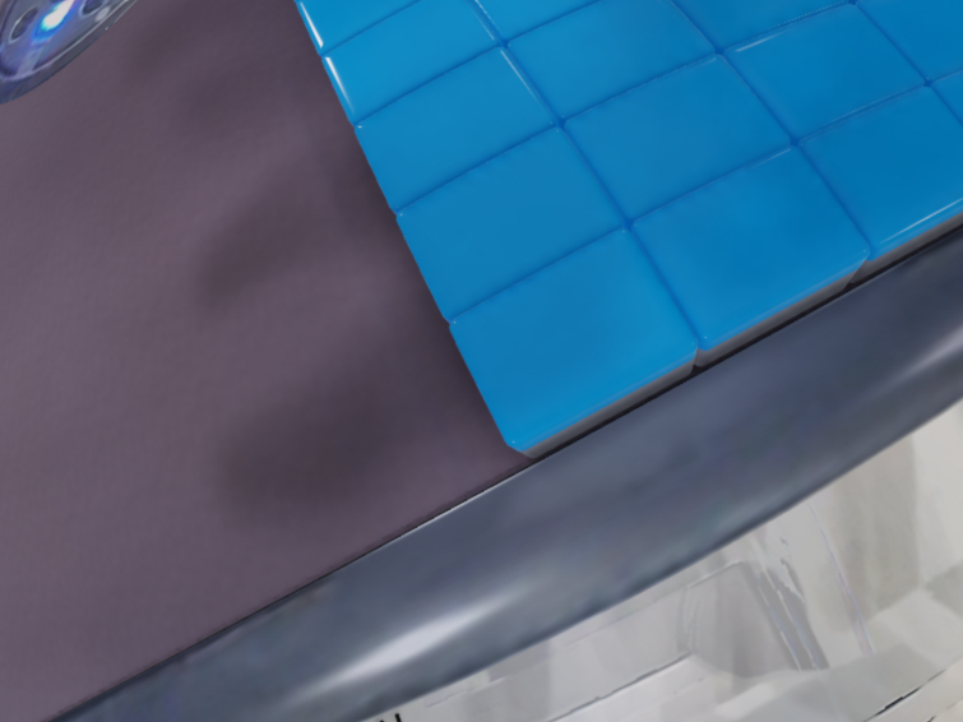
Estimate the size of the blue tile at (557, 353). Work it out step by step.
Real size ≈ 5.1 cm
Opposite edges: (482, 394), (669, 293)
Size in pixels = √((669 - 482)² + (394 - 293)²) = 213 px
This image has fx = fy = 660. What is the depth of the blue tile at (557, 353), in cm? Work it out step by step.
Distance from the camera = focal length · real size / size in pixels = 660 · 5.1 / 213 = 15.8 cm
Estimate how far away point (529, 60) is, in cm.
16.8
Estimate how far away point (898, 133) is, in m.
0.15
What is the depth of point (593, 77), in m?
0.16
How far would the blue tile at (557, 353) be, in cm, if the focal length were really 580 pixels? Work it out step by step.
Distance from the camera = focal length · real size / size in pixels = 580 · 5.1 / 213 = 13.9 cm
